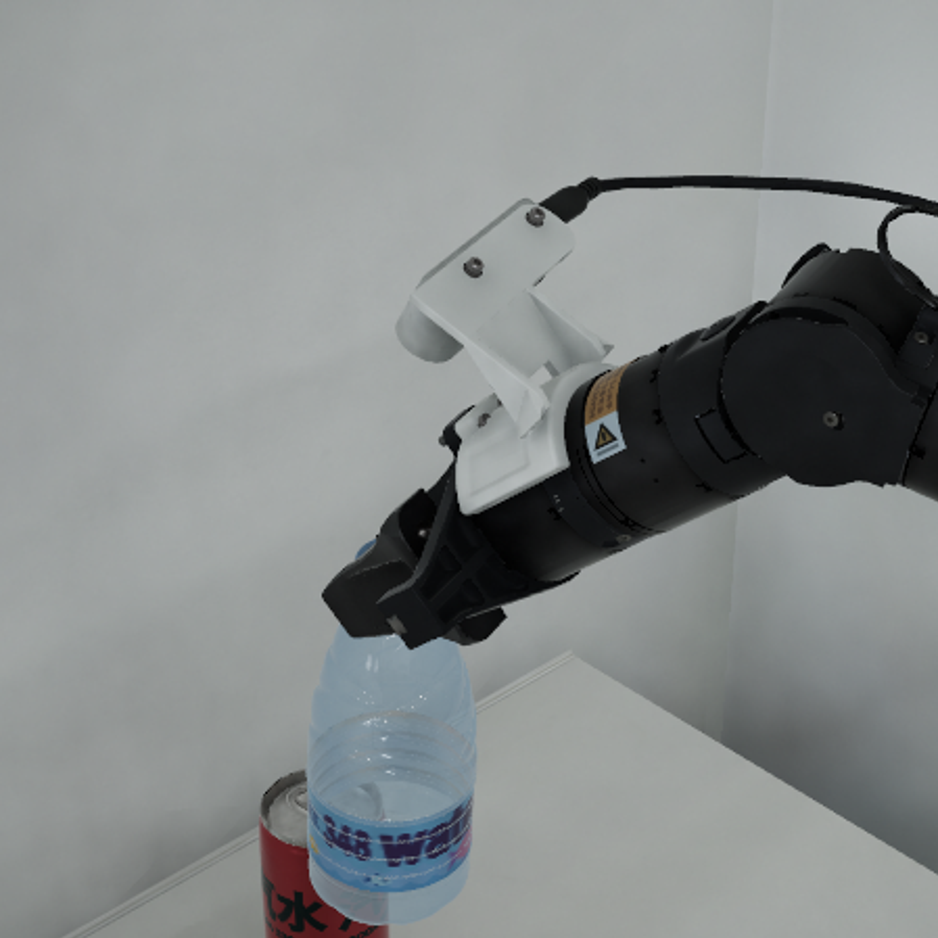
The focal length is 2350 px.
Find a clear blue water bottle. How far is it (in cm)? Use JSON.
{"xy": [410, 763], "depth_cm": 88.3}
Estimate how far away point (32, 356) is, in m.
1.022
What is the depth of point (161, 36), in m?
1.006
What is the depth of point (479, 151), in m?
1.184
